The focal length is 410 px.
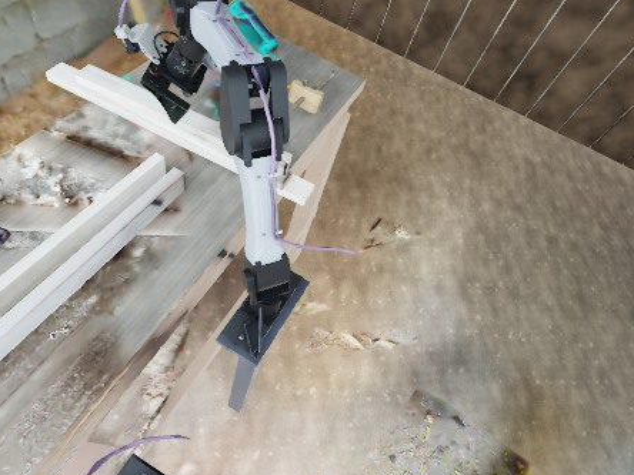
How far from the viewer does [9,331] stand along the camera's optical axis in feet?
2.155

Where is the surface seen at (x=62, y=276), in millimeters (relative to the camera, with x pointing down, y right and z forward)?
(72, -477, 729)

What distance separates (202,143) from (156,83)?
0.227 m

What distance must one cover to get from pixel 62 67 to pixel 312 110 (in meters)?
0.684

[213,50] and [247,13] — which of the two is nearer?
[213,50]

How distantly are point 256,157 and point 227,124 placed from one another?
0.210ft

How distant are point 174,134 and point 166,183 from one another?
0.192 meters

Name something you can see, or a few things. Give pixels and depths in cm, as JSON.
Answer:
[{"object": "wooden marking gauge", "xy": [310, 103], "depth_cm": 122.0}]

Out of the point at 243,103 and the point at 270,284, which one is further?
the point at 270,284

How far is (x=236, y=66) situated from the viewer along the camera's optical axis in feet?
1.878

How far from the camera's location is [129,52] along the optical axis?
0.790 m

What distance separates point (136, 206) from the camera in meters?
0.853

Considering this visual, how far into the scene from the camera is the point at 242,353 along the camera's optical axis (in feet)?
2.563

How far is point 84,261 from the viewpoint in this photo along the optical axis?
75.6 cm

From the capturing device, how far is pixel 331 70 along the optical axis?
1372 millimetres

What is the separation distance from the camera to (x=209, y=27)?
638mm

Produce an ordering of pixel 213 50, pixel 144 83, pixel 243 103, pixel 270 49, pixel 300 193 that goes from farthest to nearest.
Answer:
pixel 270 49
pixel 300 193
pixel 144 83
pixel 213 50
pixel 243 103

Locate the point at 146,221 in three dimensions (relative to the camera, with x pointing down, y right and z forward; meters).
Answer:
(-0.034, -0.381, 0.886)
